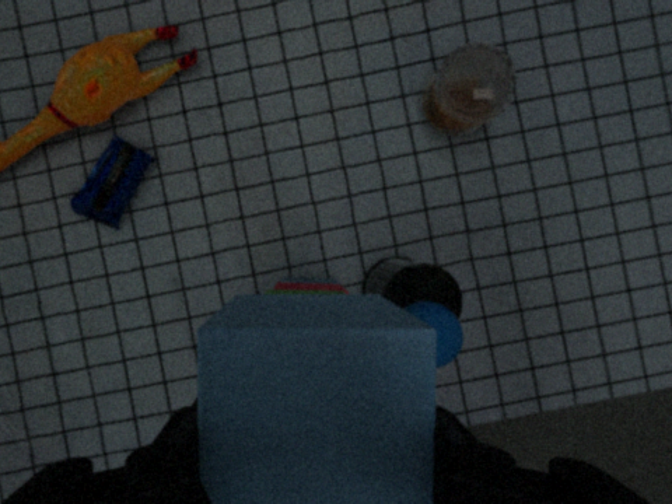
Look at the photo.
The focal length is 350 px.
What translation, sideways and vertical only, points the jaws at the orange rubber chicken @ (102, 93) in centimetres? Left by 23.0 centimetres, then up by 24.3 centimetres.
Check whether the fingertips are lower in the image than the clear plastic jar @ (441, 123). Yes.
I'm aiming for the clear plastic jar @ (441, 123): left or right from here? Right.
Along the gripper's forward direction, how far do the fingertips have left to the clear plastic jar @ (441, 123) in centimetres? 31.0 centimetres.
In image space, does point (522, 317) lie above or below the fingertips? Above.
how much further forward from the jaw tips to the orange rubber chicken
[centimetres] 28.4 centimetres.
